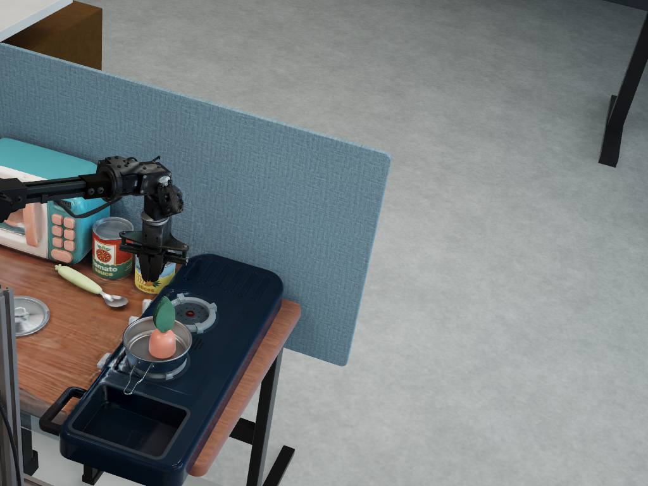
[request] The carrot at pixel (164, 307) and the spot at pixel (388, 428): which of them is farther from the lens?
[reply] Probably the spot at pixel (388, 428).
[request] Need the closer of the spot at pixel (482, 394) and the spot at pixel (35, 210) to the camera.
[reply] It's the spot at pixel (35, 210).
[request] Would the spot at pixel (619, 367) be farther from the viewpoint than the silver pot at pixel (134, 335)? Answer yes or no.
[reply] Yes
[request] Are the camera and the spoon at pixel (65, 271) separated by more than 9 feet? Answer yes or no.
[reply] No
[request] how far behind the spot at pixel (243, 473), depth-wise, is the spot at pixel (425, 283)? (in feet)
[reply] About 2.4 feet further away.
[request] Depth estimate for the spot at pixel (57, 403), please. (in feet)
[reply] About 4.1 feet.
